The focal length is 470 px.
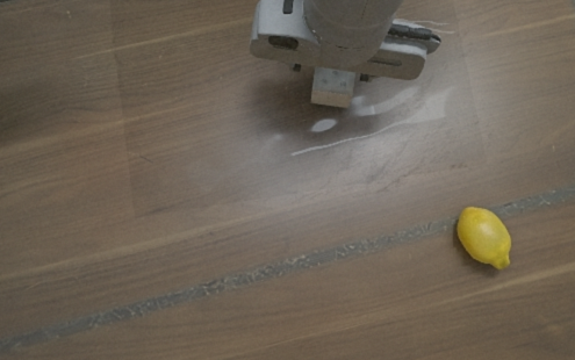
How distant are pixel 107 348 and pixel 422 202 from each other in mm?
468

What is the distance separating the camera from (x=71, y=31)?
27.06 inches

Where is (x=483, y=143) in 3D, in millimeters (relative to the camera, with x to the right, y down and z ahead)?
(275, -51, 652)

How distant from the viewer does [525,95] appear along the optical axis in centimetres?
66.1

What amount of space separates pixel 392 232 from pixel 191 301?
0.945 ft

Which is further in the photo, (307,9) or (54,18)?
(54,18)

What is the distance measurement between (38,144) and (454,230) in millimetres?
590

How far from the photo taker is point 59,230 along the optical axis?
2.113 feet

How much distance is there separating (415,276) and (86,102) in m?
0.52

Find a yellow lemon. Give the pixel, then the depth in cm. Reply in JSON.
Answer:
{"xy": [483, 246], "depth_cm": 57.8}

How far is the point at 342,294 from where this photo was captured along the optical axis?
62.4cm

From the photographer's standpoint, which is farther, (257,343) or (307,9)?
(257,343)

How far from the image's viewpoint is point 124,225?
25.33 inches

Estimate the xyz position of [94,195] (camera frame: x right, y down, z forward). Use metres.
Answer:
(-0.267, 0.022, 0.651)

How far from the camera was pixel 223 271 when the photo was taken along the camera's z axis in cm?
63.2

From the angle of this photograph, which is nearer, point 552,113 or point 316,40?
point 316,40

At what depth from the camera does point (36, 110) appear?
670mm

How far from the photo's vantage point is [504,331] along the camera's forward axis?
613 mm
